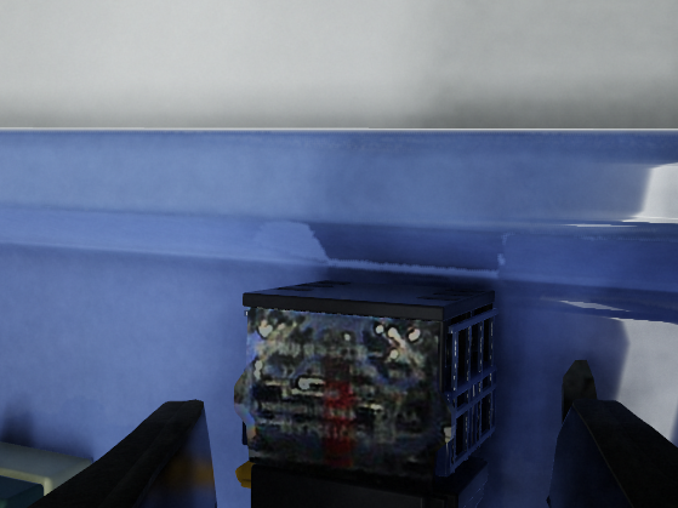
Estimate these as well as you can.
Q1. Tell me which of the point at <186, 241> and the point at <114, 95> is more distant from the lens.
A1. The point at <114, 95> is further away.

Q2. Seen from the camera, which is farther off, the point at <469, 269> or the point at <198, 24>?
A2. The point at <198, 24> is the farther one.

Q3. What's the distance to the point at <104, 443> from the camera position? A rough figure will do.
A3. Somewhere near 7 inches.

Q4. closer one? the point at <140, 314> / the point at <262, 329>
A4. That's the point at <262, 329>.

Q5. From the point at <114, 95>, how far is the point at <469, 269>? A rough figure will do.
A5. 4 inches or so.

Q6. If I drew a straight line from the point at <104, 443> to the point at <198, 24>, how long would it be? A rough figure will do.
A6. It comes to 4 inches.

